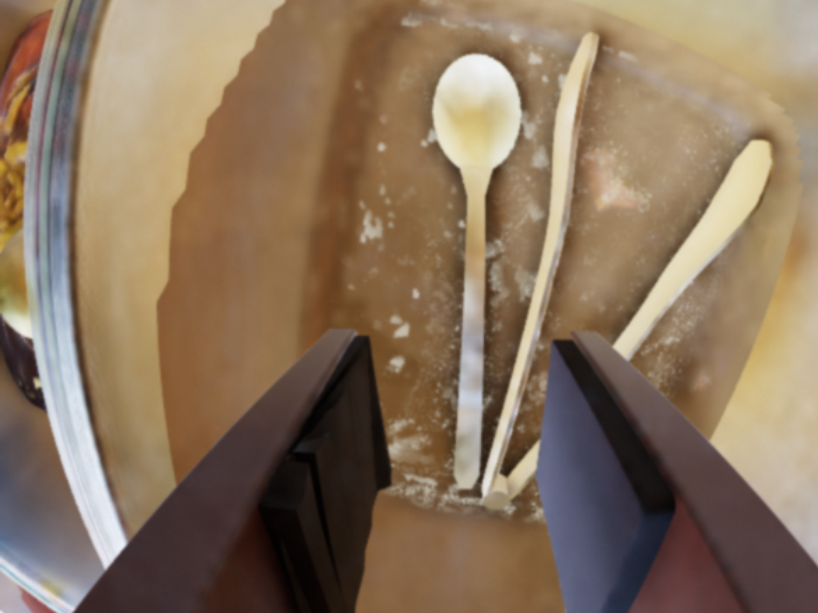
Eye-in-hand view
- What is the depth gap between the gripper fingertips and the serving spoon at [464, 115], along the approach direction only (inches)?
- approx. 5.8 inches
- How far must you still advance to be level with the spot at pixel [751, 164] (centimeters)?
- approx. 12.4 centimeters
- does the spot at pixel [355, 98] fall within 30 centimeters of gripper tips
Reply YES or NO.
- YES
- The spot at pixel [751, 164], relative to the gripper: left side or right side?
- right
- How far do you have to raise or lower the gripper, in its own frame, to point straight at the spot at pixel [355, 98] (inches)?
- up: 3.1 inches
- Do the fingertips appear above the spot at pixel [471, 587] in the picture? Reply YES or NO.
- YES
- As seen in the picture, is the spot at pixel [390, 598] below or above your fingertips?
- below
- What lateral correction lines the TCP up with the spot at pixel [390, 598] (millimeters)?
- left: 32 millimeters
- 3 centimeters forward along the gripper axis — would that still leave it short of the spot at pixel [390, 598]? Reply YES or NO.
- YES
